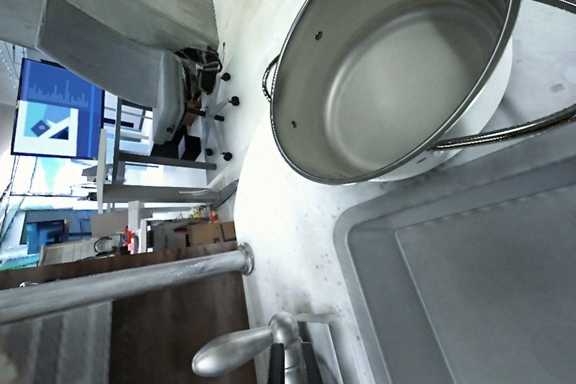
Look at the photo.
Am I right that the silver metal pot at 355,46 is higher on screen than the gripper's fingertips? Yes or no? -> Yes
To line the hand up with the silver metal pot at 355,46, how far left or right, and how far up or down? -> Right 55 millimetres, up 212 millimetres
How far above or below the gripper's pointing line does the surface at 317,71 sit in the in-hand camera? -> Up 196 millimetres
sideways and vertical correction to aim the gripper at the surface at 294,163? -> Right 3 millimetres, up 111 millimetres
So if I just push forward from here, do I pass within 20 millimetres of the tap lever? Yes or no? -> No
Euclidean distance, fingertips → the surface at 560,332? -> 168 millimetres
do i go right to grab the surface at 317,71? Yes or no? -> Yes
